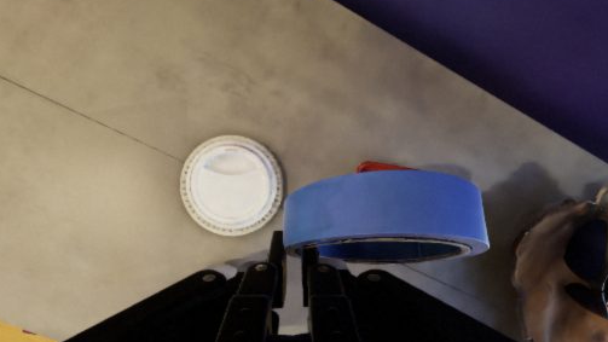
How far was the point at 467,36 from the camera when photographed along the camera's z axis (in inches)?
13.49

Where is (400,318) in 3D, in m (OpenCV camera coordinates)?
(0.034, 0.053, 0.100)

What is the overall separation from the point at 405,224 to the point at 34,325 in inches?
15.06

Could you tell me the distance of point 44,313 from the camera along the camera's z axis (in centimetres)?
28.3

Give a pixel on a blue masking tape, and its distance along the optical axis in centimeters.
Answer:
(412, 201), 10.6 centimeters

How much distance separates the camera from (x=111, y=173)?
29.8cm

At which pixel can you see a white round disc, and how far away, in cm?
[194, 214], 29.9 cm

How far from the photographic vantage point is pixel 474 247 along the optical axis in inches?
4.87

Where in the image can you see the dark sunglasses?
[592,258]

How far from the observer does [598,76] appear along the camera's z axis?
0.32 meters

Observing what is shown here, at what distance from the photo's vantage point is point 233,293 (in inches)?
4.01

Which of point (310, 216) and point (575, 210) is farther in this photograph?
point (575, 210)

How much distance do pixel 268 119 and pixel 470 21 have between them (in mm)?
226

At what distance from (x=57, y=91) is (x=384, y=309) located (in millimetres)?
353

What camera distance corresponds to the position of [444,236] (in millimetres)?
105

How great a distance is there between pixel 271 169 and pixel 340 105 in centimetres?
10.4

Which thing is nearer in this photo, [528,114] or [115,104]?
[115,104]

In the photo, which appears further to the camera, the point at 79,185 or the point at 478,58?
the point at 478,58

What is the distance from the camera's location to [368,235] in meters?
0.10

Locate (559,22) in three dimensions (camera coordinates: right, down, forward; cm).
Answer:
(22.2, -12.7, 28.0)
